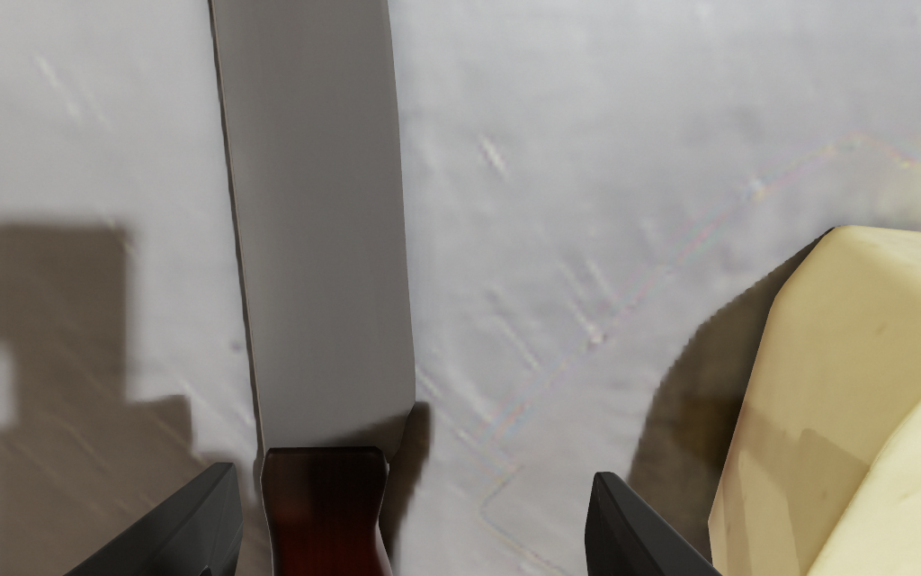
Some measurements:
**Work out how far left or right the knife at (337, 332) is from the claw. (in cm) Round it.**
It's 2 centimeters left.

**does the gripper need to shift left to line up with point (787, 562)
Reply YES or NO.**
NO

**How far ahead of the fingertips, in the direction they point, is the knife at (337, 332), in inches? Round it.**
Looks like 2 inches.

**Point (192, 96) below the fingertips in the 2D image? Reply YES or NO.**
NO.

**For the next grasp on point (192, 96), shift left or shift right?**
left

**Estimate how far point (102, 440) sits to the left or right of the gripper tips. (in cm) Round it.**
About 8 centimeters left, I think.

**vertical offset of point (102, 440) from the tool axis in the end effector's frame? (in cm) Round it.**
The gripper should go 4 centimeters down.

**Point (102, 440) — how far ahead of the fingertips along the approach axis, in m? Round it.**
About 0.06 meters.

